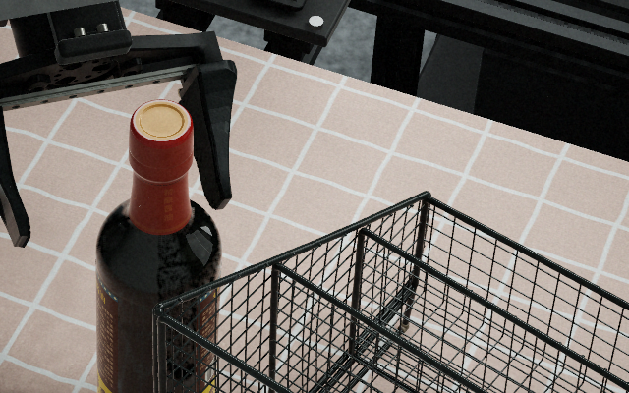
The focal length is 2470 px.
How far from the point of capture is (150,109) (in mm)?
1128

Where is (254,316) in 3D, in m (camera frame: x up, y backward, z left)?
(-0.066, -1.361, 0.033)

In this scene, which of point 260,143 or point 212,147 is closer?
point 212,147

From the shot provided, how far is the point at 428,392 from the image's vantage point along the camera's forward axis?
4.373ft

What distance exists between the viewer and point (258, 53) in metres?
1.50

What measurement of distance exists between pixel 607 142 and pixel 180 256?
73.2cm

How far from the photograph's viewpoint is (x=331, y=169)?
1437 mm

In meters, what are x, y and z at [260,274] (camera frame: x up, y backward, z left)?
(-0.044, -1.381, 0.030)

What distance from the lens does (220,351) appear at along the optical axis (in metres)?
1.05

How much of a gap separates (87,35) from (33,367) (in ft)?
0.67

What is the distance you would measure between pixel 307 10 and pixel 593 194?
0.21 m

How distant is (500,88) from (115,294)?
0.71 m

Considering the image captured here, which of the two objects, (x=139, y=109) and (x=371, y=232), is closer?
(x=139, y=109)

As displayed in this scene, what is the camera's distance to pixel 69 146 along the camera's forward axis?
4.714 ft

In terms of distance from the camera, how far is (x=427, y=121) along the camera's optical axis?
4.816ft

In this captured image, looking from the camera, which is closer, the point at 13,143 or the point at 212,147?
the point at 212,147

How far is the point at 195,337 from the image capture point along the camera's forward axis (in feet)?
3.46
